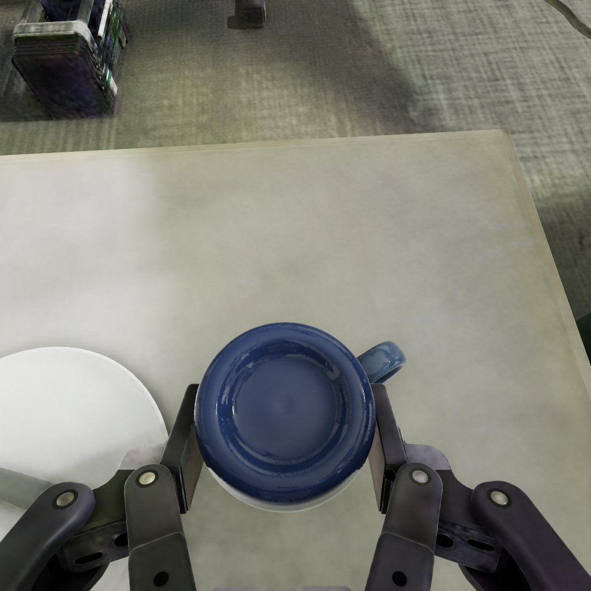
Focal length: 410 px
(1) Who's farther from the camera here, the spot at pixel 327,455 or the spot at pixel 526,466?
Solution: The spot at pixel 526,466
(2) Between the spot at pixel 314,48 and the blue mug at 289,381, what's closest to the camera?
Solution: The blue mug at 289,381
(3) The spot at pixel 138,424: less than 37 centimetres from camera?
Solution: Yes
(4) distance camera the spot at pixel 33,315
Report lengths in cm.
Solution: Around 24.5 centimetres
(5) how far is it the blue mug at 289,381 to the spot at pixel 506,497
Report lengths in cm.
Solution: Around 6.6 centimetres
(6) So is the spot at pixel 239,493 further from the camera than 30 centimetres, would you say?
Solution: No
